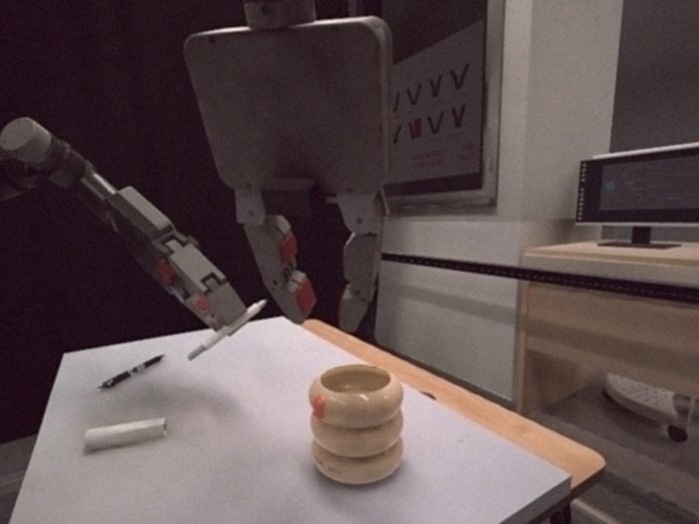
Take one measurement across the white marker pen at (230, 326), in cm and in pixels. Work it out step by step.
Real span ≈ 13.2 cm
Opposite edges: (188, 359), (266, 300)
Apparent span = √((266 − 188)² + (359 − 300)²) = 98 px
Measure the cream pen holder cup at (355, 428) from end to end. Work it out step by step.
Real span ≈ 13.1 cm
Opposite edges: (355, 364), (355, 484)
Apparent span = 484 − 364 = 120 px
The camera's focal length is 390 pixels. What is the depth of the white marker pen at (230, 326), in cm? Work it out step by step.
Distance = focal length × real span / apparent span = 390 × 13.2 / 98 = 52.5 cm
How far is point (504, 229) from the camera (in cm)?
159.9
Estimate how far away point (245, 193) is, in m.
0.34
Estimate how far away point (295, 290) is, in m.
0.40
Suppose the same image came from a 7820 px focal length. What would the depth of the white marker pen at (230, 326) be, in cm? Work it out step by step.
Distance = focal length × real span / apparent span = 7820 × 13.2 / 98 = 1053.3 cm
